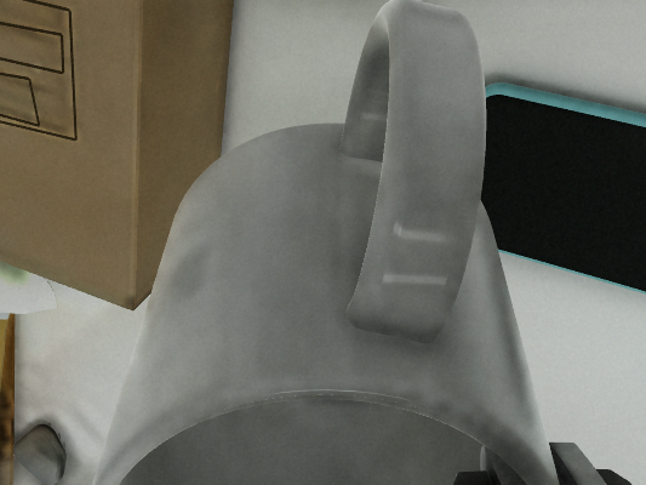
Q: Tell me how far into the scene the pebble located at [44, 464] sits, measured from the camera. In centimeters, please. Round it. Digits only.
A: 56
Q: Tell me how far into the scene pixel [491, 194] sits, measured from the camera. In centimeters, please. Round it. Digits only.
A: 36
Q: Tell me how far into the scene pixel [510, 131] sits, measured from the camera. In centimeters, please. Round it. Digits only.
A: 34
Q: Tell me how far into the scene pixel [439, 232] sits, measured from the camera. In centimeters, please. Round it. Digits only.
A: 12
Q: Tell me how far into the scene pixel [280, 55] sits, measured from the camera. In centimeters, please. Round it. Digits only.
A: 37
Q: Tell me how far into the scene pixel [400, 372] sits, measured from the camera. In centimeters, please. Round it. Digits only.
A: 12
